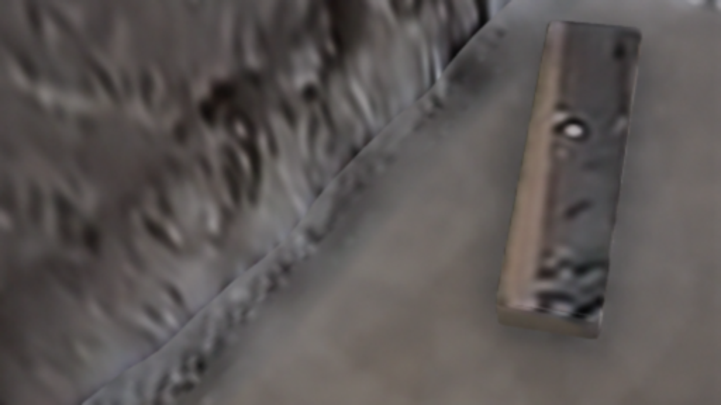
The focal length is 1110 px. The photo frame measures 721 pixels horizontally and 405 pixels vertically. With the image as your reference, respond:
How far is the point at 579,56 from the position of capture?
350mm

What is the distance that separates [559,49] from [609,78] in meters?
0.02

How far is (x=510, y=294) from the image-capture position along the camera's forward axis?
12.39 inches

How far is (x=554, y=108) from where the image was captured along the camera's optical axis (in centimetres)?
34.2

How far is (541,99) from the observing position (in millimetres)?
345

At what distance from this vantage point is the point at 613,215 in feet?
1.06

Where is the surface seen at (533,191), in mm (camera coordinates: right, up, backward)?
(51, 3, -330)

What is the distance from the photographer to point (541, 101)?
34.4 centimetres

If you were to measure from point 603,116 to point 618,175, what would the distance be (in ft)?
0.07

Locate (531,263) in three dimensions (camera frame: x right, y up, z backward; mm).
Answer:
(49, -18, -318)

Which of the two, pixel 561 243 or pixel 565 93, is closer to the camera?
pixel 561 243

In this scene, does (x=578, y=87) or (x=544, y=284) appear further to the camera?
(x=578, y=87)

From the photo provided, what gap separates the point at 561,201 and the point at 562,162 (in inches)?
0.53

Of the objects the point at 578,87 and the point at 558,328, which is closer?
the point at 558,328

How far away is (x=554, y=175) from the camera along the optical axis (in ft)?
1.09

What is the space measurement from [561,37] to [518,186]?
0.183 ft

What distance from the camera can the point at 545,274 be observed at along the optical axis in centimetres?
31.6
